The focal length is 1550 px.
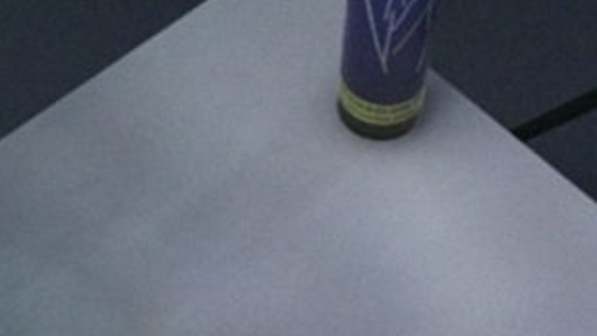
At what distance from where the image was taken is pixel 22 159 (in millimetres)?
1042

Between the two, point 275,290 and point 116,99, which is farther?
point 116,99

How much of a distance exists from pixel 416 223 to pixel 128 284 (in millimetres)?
191

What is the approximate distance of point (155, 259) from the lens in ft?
3.290

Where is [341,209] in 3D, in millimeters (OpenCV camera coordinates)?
(28, 27, 1029)

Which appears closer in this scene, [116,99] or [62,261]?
[62,261]

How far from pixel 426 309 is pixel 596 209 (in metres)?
0.142

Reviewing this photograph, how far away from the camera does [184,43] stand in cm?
110.2

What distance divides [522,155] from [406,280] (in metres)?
0.130

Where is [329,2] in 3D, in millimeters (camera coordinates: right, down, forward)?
(22, -120, 1128)

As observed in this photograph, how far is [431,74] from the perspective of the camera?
1.094m

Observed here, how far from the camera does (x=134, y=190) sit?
1.032 m

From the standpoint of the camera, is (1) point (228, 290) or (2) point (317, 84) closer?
(1) point (228, 290)

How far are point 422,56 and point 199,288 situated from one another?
204 mm

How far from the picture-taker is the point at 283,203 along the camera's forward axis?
1030mm

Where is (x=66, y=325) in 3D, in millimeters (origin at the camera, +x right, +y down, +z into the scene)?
(-142, 97, 975)

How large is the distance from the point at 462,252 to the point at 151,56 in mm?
261

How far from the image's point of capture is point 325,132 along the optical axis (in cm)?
106.3

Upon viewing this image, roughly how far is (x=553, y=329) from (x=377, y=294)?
4.49 inches

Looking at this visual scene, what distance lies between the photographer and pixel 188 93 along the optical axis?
107.7cm

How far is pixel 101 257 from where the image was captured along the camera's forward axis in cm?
100.2
